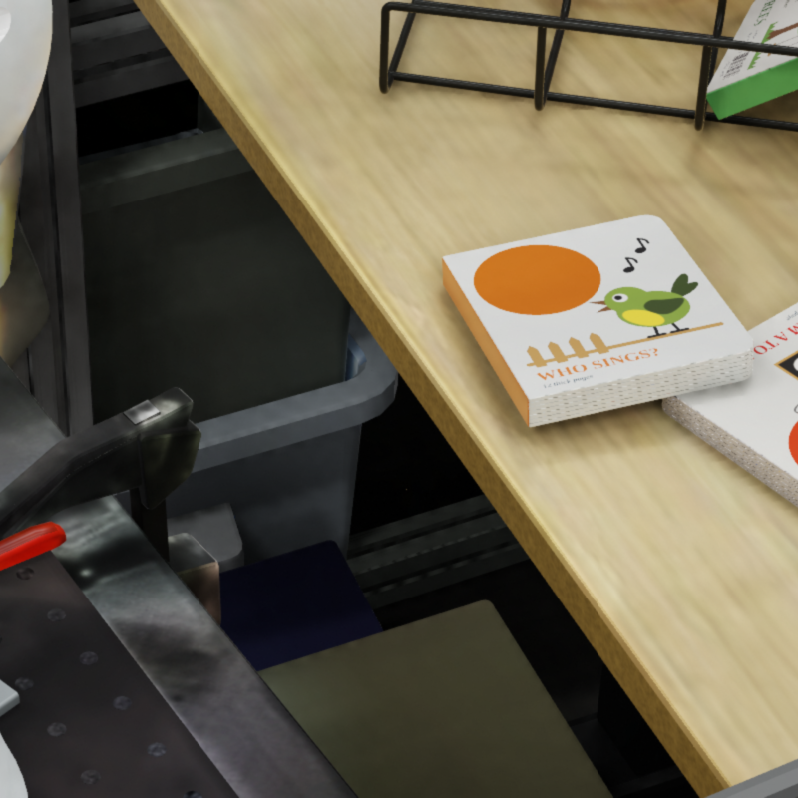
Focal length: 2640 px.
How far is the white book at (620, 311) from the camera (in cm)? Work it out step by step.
Real size ~ 9.1 cm
Edge pixels: (477, 343), (716, 291)
Size in the image = sqrt((716 - 477)**2 + (343 - 291)**2) = 245 px
Distance from the camera = focal length * real size / size in the image = 2640 * 9.1 / 245 = 98.1 cm
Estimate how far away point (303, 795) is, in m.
0.896
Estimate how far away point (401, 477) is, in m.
2.065
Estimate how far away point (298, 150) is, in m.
1.098
